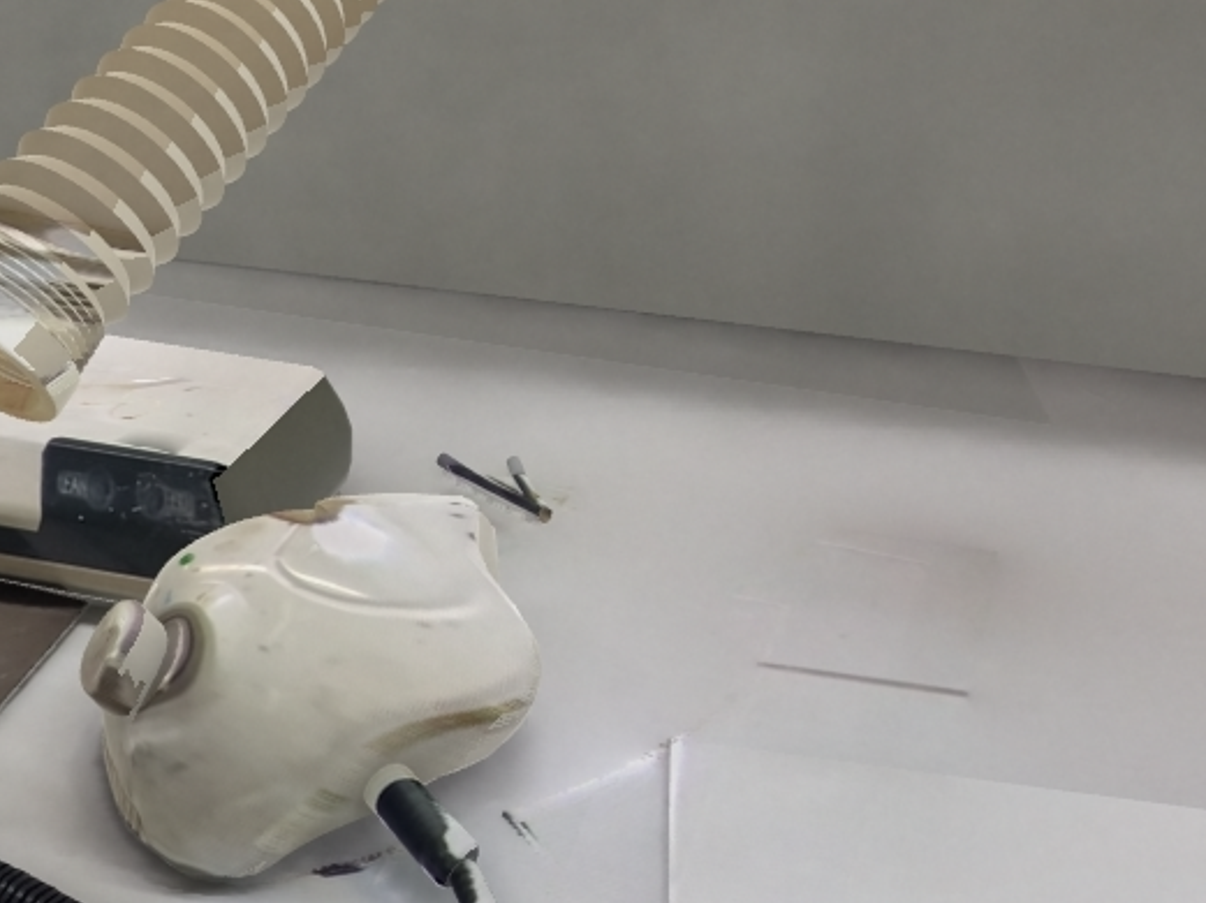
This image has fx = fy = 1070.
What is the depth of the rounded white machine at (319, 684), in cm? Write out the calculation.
Real size ≈ 14.5 cm
Edges: (88, 642), (522, 721)
Apparent size = √((522 - 88)² + (721 - 642)²) = 441 px
Depth = focal length · real size / apparent size = 1070 · 14.5 / 441 = 35.2 cm
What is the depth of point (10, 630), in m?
0.438
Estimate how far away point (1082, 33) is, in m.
0.719
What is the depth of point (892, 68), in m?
0.742
